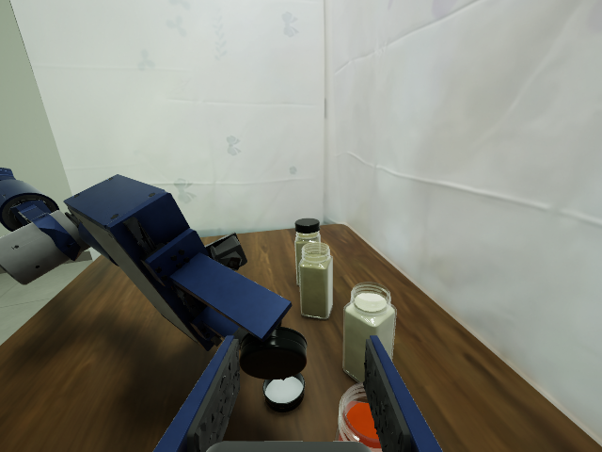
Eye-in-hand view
How far is the spot at pixel (84, 303) beyond the clear spice jar seen at (316, 259) as seen from the camera (cm)? Roughly is fine. Leave out the unit.
Answer: 9
How far away from the viewer does the spot at pixel (275, 346) sit (cm)? Roughly is fine. Leave out the unit.
Answer: 15
How far away from the viewer does the spot at pixel (238, 399) sit (cm)? Roughly is fine. Leave out the unit.
Answer: 27
